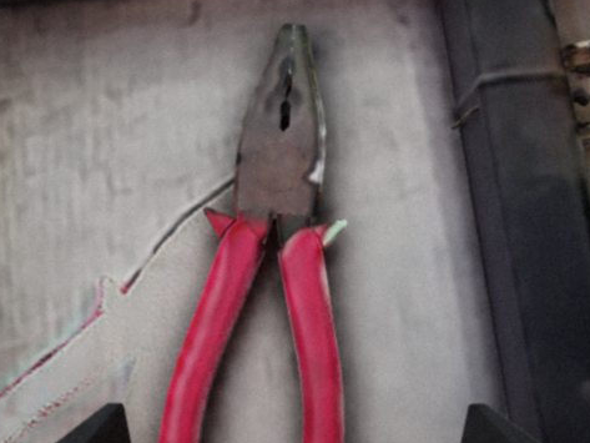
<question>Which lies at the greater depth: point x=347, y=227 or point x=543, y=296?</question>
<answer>point x=347, y=227</answer>
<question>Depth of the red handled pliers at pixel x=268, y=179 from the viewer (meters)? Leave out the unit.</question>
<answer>0.143</answer>
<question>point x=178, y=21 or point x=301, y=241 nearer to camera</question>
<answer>point x=301, y=241</answer>
